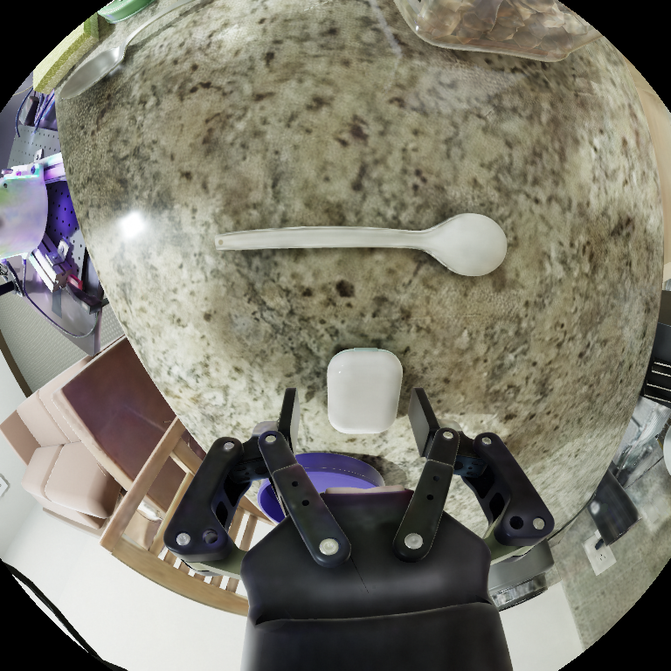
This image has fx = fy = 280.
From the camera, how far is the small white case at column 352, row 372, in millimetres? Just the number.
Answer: 151
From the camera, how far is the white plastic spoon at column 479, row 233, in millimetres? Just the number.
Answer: 125
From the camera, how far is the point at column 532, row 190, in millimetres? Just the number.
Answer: 123
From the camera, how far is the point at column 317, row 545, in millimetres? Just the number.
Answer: 66
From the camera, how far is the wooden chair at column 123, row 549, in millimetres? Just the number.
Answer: 322
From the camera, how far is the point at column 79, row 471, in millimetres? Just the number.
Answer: 763
